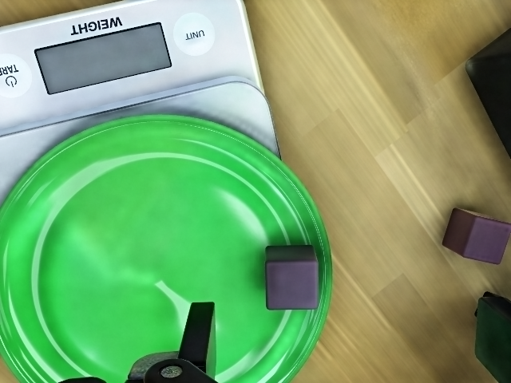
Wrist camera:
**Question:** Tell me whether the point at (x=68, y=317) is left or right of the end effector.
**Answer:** left

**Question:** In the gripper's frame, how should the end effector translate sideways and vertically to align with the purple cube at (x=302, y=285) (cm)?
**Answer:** left by 0.6 centimeters / down by 1.5 centimeters

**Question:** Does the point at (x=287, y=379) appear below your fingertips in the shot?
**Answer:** yes

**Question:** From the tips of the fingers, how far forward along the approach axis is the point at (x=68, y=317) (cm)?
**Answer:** 7.2 centimeters

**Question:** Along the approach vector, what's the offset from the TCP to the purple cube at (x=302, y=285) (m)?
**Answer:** 0.058 meters

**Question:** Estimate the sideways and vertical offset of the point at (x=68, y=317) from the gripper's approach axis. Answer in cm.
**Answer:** left by 12.5 centimeters / down by 3.8 centimeters

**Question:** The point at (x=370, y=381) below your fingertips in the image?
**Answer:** yes

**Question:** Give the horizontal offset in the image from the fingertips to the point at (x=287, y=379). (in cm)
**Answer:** left by 1.1 centimeters

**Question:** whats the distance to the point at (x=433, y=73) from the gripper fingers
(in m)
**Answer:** 0.175 meters

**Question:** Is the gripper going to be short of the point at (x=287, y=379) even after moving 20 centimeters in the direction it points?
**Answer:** no

